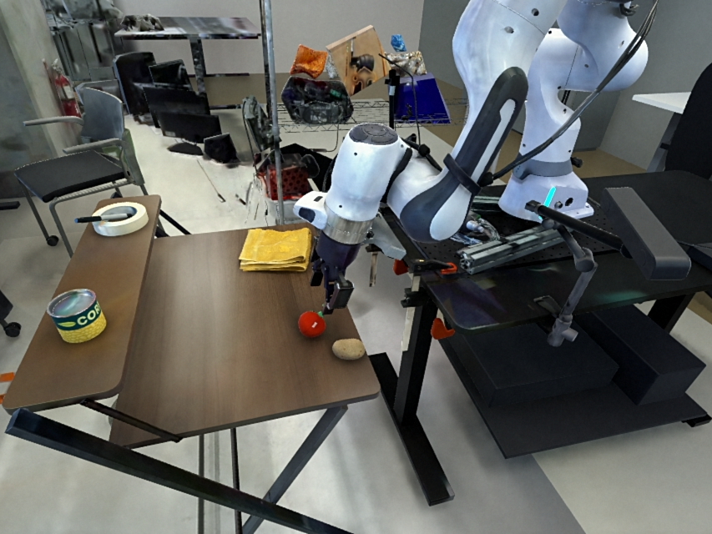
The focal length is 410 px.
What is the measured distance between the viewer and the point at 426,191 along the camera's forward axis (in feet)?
1.911

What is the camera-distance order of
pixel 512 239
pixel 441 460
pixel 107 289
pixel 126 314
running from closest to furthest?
pixel 126 314 < pixel 107 289 < pixel 512 239 < pixel 441 460

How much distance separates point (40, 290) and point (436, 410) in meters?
1.973

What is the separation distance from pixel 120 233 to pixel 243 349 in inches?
14.96

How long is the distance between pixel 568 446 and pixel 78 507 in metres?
1.584

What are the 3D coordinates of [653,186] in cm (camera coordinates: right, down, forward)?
(98.6, -26.7, 139.2)

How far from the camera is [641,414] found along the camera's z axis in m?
1.372

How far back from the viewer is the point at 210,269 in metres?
1.001

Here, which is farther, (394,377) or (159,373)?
(394,377)

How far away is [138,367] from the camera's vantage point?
0.744m

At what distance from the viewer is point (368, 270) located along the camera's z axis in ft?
7.368

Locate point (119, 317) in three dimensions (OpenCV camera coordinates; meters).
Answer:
(-0.393, 0.084, 0.666)

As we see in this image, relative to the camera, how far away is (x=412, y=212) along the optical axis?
0.589m

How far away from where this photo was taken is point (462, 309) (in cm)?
81.6

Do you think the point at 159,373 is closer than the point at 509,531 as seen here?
Yes

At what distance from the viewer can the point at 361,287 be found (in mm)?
2121

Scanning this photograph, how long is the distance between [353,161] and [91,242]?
623mm
